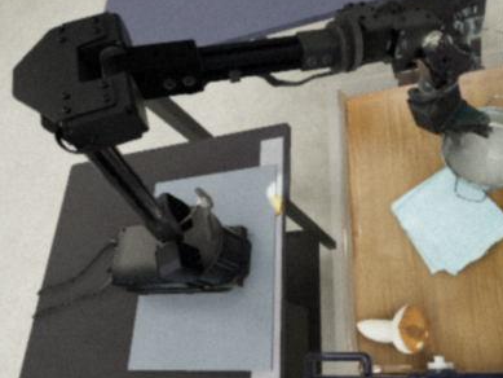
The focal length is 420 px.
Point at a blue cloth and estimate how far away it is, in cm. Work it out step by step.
Location: (424, 218)
Edge pixels: (426, 180), (478, 258)
Apparent span = √((478 − 426)² + (258 − 180)²) = 94 px
Physical span ≈ 12.1 cm
Depth = focal length × physical span ÷ apparent span = 420 × 12.1 ÷ 94 = 54.1 cm
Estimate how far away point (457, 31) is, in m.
0.40
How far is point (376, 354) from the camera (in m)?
0.51
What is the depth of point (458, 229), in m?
0.53
